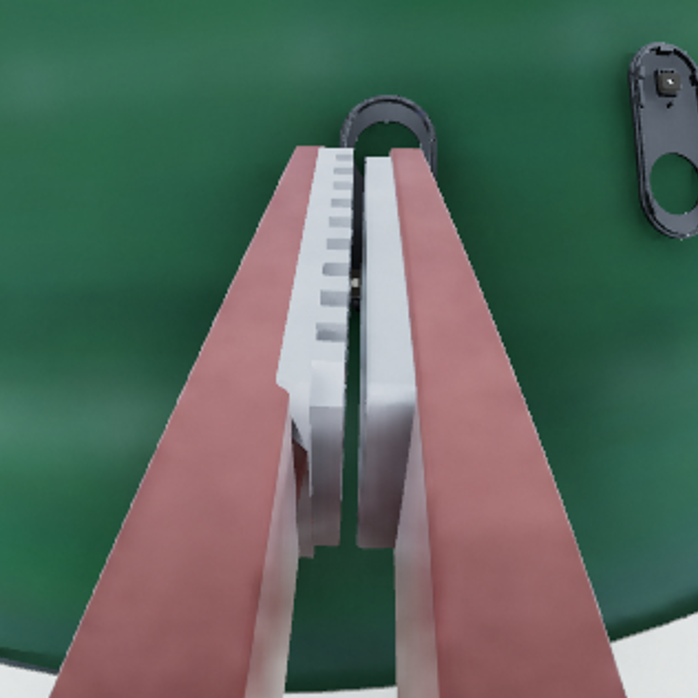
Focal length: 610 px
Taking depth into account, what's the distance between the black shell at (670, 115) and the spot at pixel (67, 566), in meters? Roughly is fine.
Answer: 0.12
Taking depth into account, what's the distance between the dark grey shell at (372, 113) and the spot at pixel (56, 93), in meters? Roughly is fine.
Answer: 0.05
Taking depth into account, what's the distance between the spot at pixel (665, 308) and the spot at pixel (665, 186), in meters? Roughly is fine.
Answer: 0.02
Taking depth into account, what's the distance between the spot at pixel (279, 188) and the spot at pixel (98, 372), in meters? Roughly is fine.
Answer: 0.05
